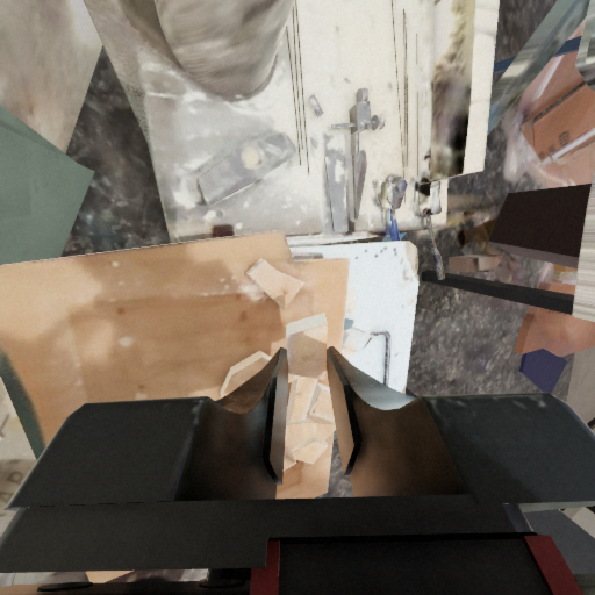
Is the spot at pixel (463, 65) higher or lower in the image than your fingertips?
higher
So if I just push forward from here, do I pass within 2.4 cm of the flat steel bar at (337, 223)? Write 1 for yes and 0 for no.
0
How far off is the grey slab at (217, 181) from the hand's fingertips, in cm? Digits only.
19.7
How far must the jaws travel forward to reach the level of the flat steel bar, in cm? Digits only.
20.7
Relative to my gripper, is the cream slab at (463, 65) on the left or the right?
right
